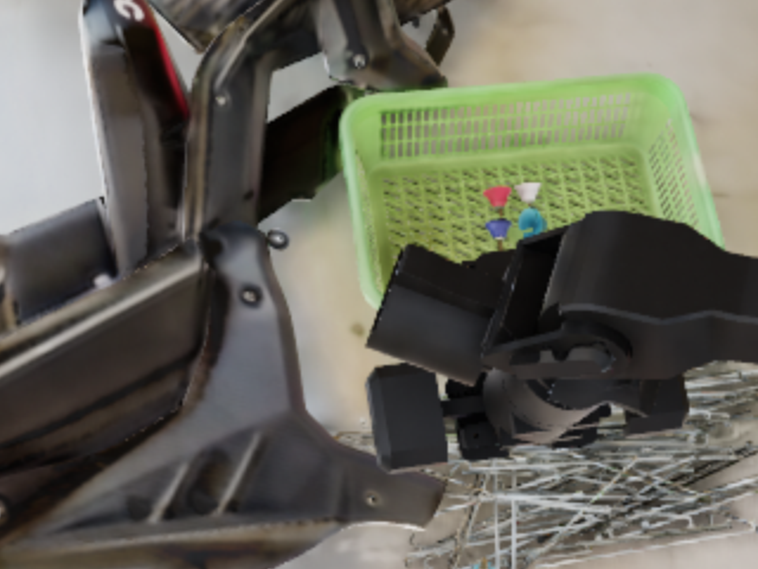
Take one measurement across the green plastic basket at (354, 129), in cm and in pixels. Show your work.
Real size ≈ 27.3 cm
Edges: (348, 207), (698, 144)
Size in the image = sqrt((698 - 348)^2 + (207 - 144)^2) = 356 px
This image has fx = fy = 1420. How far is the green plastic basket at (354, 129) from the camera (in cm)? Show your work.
Distance from the camera = focal length * real size / size in the image = 1420 * 27.3 / 356 = 108.9 cm
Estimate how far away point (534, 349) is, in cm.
67.4
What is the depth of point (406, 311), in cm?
71.2
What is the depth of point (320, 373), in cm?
106.4
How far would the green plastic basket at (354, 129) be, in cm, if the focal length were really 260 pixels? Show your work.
Distance from the camera = focal length * real size / size in the image = 260 * 27.3 / 356 = 19.9 cm
